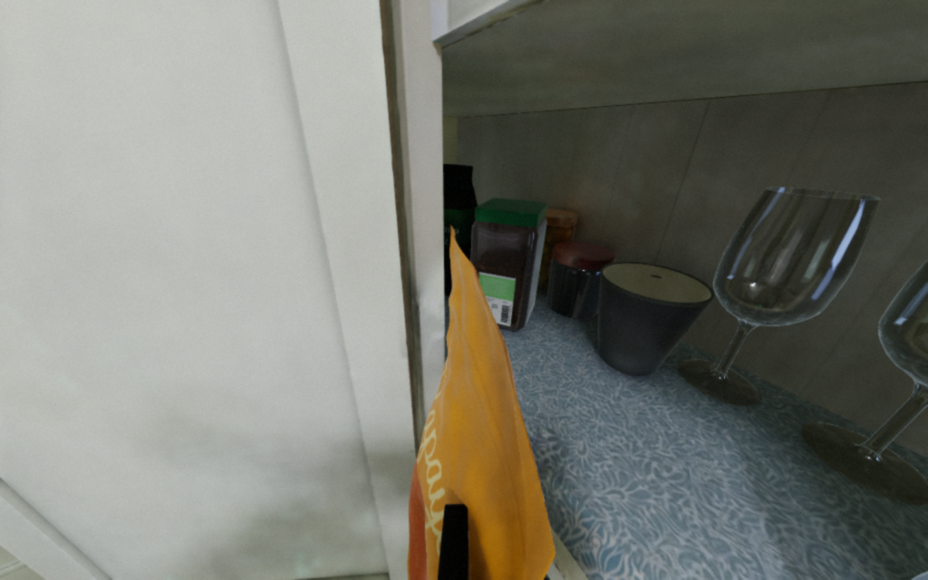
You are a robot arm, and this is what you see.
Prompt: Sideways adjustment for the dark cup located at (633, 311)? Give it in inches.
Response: 6.0in to the right or so.

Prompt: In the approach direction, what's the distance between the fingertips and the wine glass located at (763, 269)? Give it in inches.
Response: Close to 6.3in.

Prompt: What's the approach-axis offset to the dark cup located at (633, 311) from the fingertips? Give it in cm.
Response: The dark cup located at (633, 311) is 18.9cm ahead.

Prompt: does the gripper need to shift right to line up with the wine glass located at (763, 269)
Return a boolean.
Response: true

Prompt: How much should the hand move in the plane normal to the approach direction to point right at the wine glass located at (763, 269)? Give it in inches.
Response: The gripper should go 9.2in to the right and 2.0in up.

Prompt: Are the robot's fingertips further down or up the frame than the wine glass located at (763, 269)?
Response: The robot's fingertips are further down in the frame.

